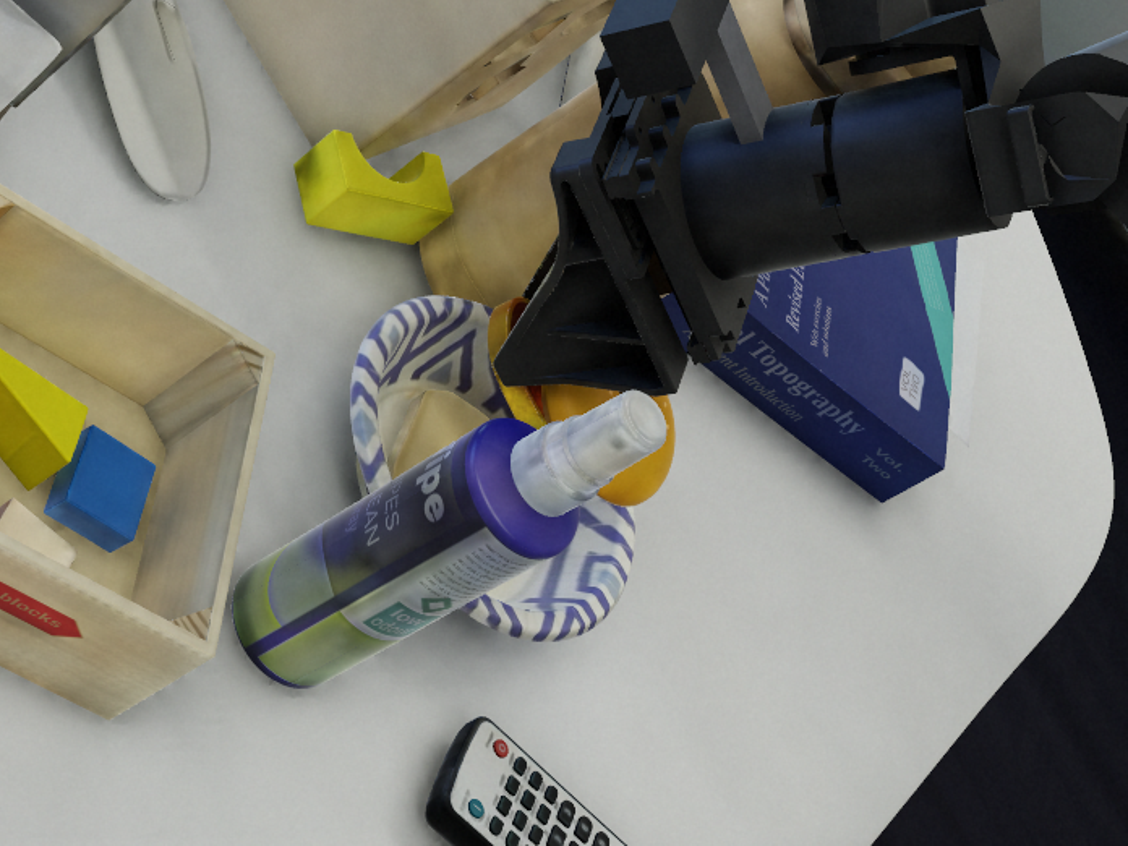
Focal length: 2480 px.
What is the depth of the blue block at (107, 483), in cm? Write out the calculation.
Actual size ≈ 3.6 cm
Edge pixels: (77, 534), (129, 449)
Size in pixels = √((129 - 77)² + (534 - 449)²) = 100 px
Depth = focal length × actual size / size in pixels = 2480 × 3.6 / 100 = 89.3 cm
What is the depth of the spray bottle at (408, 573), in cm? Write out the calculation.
Actual size ≈ 5.0 cm
Edge pixels: (365, 496), (434, 620)
Size in pixels = √((434 - 365)² + (620 - 496)²) = 142 px
Depth = focal length × actual size / size in pixels = 2480 × 5.0 / 142 = 87.3 cm
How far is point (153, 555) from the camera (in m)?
0.879
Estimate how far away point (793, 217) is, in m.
0.855
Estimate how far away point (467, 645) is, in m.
0.989
